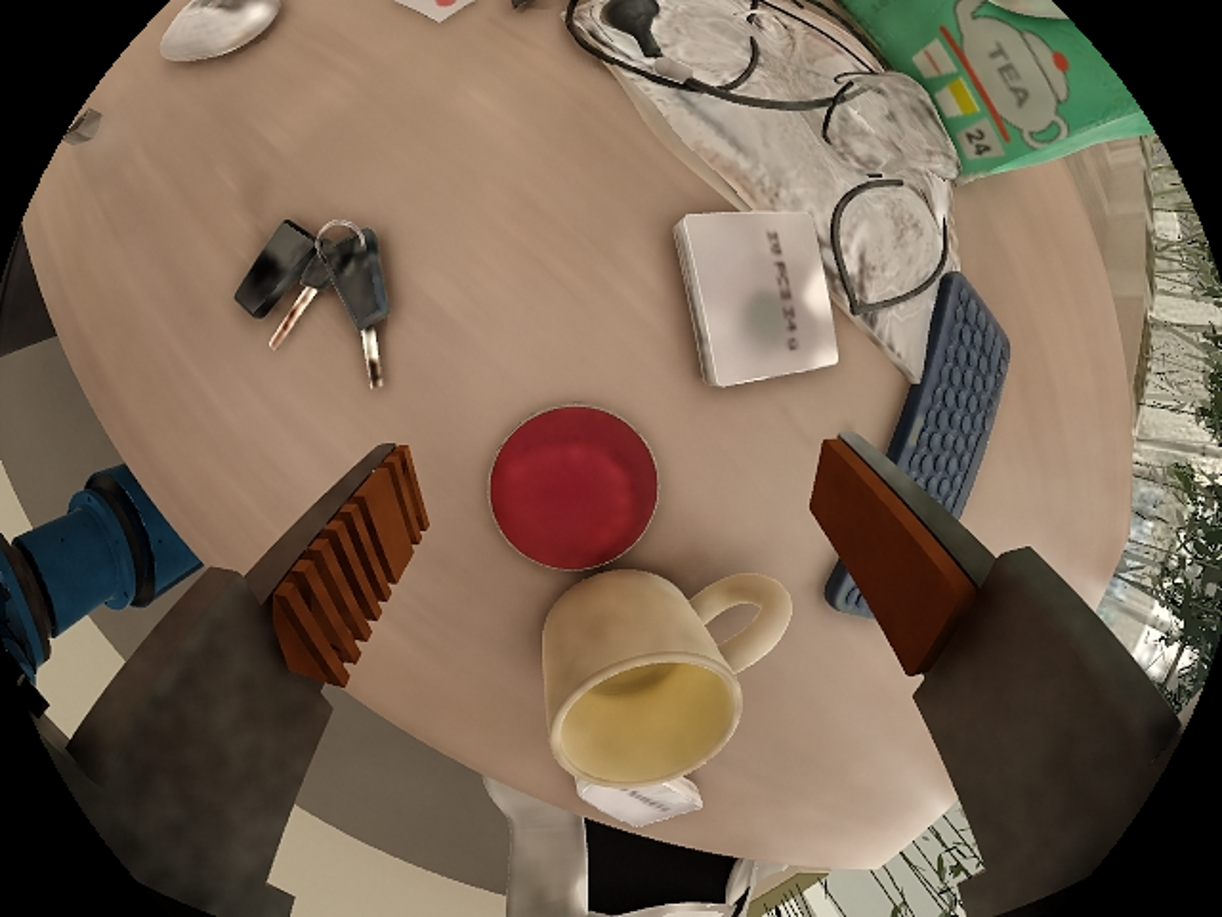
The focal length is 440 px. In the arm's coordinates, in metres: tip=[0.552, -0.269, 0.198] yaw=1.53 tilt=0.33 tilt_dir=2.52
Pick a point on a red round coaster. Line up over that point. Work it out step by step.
Red round coaster: pixel (558, 455)
Going straight down, the gripper lands at: (561, 407)
Error right in the image ~ -0.003 m
Error up in the image ~ -0.025 m
Image right, in the arm's axes = (cos(yaw), sin(yaw)) = (cos(1.53), sin(1.53)) = (0.041, 0.999)
Image up, in the arm's axes = (-sin(yaw), cos(yaw)) = (-0.999, 0.041)
Move = error right * image right + error up * image up = -0.003 * (0.041, 0.999) + (-0.025) * (-0.999, 0.041) = (0.025, -0.004) m
New position = tip + move = (0.552, -0.269) + (0.025, -0.004) = (0.577, -0.273) m
Distance to move = sqrt(0.025**2 + (-0.004)**2) = 0.025 m
Lined up to begin with (within 0.02 m)? 0.025 >= 0.02, so no
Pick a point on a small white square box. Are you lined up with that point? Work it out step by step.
Small white square box: pixel (736, 266)
Going straight down, the gripper lands at: (561, 407)
Error right in the image ~ 0.090 m
Error up in the image ~ 0.072 m
Image right, in the arm's axes = (cos(yaw), sin(yaw)) = (cos(1.53), sin(1.53)) = (0.041, 0.999)
Image up, in the arm's axes = (-sin(yaw), cos(yaw)) = (-0.999, 0.041)
Move = error right * image right + error up * image up = 0.090 * (0.041, 0.999) + 0.072 * (-0.999, 0.041) = (-0.068, 0.093) m
New position = tip + move = (0.552, -0.269) + (-0.068, 0.093) = (0.484, -0.176) m
Distance to move = sqrt((-0.068)**2 + 0.093**2) = 0.115 m
Lined up (within 0.02 m)? 0.115 >= 0.02, so no
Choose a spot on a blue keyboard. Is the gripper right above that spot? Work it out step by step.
Blue keyboard: pixel (944, 398)
Going straight down, the gripper lands at: (561, 407)
Error right in the image ~ 0.268 m
Error up in the image ~ 0.003 m
Image right, in the arm's axes = (cos(yaw), sin(yaw)) = (cos(1.53), sin(1.53)) = (0.041, 0.999)
Image up, in the arm's axes = (-sin(yaw), cos(yaw)) = (-0.999, 0.041)
Move = error right * image right + error up * image up = 0.268 * (0.041, 0.999) + 0.003 * (-0.999, 0.041) = (0.008, 0.268) m
New position = tip + move = (0.552, -0.269) + (0.008, 0.268) = (0.560, -0.001) m
Distance to move = sqrt(0.008**2 + 0.268**2) = 0.268 m
Lined up (within 0.02 m)? 0.268 >= 0.02, so no
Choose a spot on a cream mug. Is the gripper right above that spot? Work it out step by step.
Cream mug: pixel (615, 723)
Going straight down, the gripper lands at: (561, 407)
Error right in the image ~ 0.017 m
Error up in the image ~ -0.179 m
Image right, in the arm's axes = (cos(yaw), sin(yaw)) = (cos(1.53), sin(1.53)) = (0.041, 0.999)
Image up, in the arm's axes = (-sin(yaw), cos(yaw)) = (-0.999, 0.041)
Move = error right * image right + error up * image up = 0.017 * (0.041, 0.999) + (-0.179) * (-0.999, 0.041) = (0.180, 0.010) m
New position = tip + move = (0.552, -0.269) + (0.180, 0.010) = (0.732, -0.259) m
Distance to move = sqrt(0.180**2 + 0.010**2) = 0.180 m
Lined up (within 0.02 m)? 0.180 >= 0.02, so no
